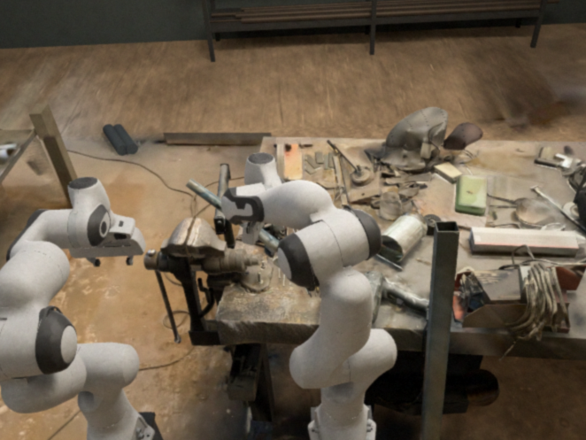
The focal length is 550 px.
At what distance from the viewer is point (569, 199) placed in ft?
6.911

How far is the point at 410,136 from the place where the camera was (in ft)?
7.397

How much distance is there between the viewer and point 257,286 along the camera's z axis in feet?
6.004

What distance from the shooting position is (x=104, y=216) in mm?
1331

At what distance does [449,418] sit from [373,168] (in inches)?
45.91

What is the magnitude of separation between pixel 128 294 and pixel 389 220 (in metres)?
1.669

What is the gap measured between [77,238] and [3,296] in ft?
1.061

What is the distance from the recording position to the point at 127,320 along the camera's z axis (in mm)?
2913

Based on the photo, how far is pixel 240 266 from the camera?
1.795 meters

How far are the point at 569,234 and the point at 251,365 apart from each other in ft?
3.996

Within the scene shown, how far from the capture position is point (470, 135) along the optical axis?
2.237 m

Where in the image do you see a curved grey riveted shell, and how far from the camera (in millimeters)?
(433, 129), 2243 millimeters

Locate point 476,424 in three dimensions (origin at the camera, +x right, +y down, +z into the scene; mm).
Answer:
(808, 899, 2382)

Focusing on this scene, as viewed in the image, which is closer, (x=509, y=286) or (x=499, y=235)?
(x=509, y=286)

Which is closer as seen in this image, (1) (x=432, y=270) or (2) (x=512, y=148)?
(1) (x=432, y=270)

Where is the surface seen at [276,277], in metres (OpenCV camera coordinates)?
(-0.056, 0.199, 1.881)

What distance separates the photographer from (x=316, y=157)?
2397 mm
